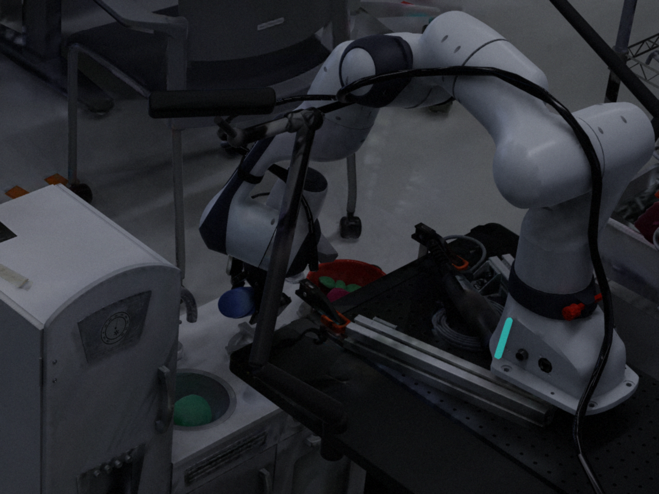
Is the blue bottle at pixel (243, 297) out past 5 meters from the camera? Answer: no
Is the toy tap spout at pixel (186, 299) out past 1 meter from the camera? Answer: yes
Is the point at (244, 441) out past 2 meters from the camera? Answer: yes
Is the point at (55, 417) out past 6 meters from the camera? Answer: no
Is the point at (436, 250) out past 5.9 meters from the camera? Answer: no
Is the point at (368, 59) out past 1 meter from the camera? Answer: yes
what depth is the point at (175, 493) at
Answer in meters. No need to be exact. Answer: about 3.0 meters
